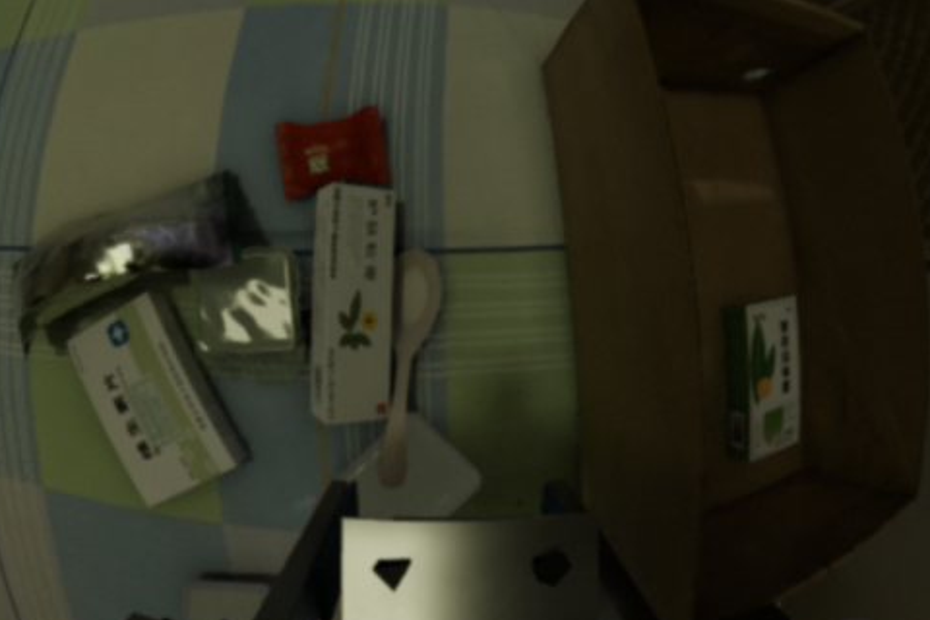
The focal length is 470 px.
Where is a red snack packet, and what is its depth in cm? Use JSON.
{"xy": [326, 165], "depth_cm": 26.6}
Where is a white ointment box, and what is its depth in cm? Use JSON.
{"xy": [355, 299], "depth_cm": 24.1}
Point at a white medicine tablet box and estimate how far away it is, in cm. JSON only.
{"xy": [150, 367], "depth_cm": 23.0}
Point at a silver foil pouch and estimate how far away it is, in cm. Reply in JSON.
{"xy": [95, 250], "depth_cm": 19.8}
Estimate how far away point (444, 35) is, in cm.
30.3
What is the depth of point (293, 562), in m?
0.095
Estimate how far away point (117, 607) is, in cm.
21.5
